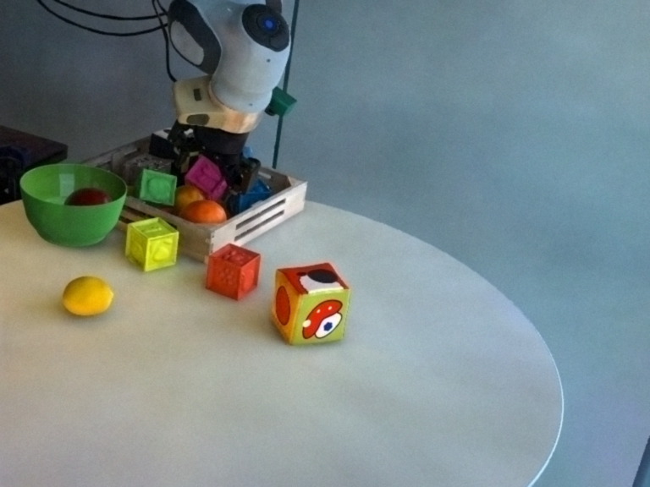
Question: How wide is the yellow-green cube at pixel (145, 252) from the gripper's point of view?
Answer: 0.07 metres

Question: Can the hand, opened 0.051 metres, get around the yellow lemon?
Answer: no

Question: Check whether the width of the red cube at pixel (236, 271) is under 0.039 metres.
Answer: no

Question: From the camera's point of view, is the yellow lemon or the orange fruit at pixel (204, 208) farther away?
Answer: the orange fruit

